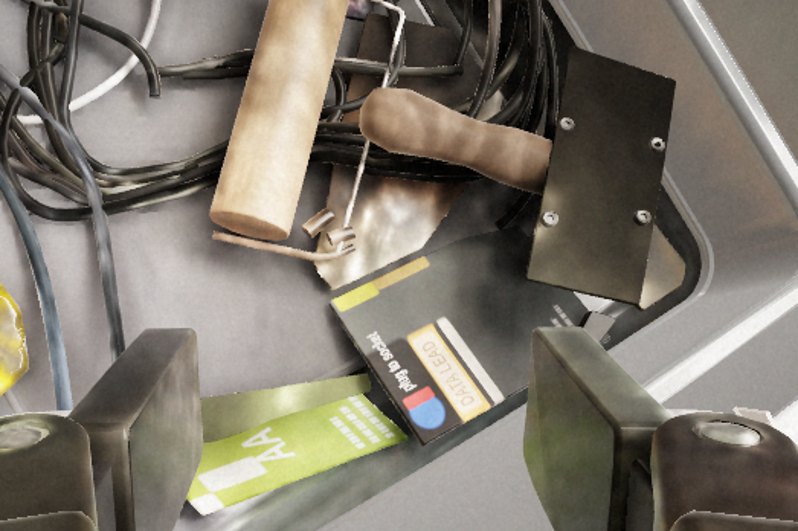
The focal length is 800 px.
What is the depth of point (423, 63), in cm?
36.9
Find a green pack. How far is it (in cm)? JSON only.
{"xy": [336, 428], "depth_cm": 33.2}
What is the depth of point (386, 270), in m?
0.36
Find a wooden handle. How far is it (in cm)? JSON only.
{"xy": [276, 176], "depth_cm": 31.8}
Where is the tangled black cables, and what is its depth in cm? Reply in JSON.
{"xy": [141, 185], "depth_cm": 33.9}
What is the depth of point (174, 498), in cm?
9.7
